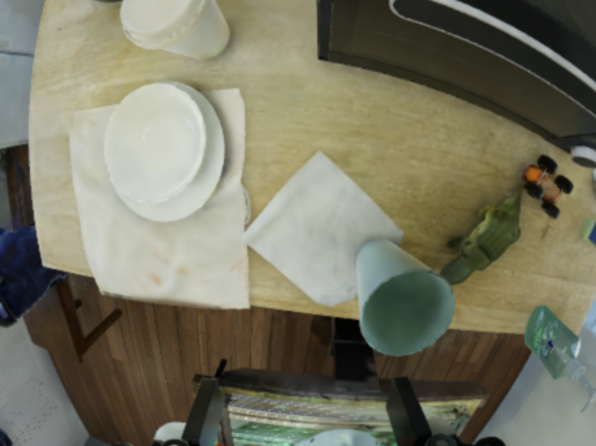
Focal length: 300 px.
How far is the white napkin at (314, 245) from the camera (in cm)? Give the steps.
Actual span: about 14.2 cm
Edge pixels: (288, 278), (362, 190)
Apparent span = sqrt((362 - 288)^2 + (278 - 190)^2) = 115 px
Depth = focal length * actual span / apparent span = 300 * 14.2 / 115 = 37.0 cm
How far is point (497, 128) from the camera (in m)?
0.28
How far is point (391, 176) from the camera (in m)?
0.32
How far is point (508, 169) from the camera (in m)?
0.30
